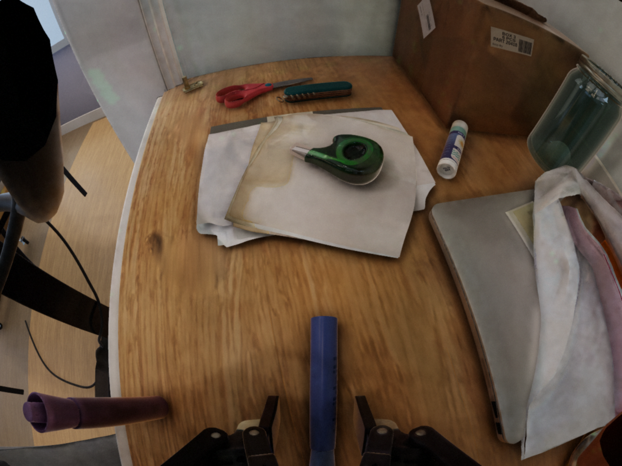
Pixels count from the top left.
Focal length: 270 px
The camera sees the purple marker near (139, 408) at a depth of 120 mm.
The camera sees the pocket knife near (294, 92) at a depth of 306 mm.
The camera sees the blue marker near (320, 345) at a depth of 164 mm.
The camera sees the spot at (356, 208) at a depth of 228 mm.
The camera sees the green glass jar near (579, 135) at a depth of 196 mm.
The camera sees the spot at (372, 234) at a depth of 216 mm.
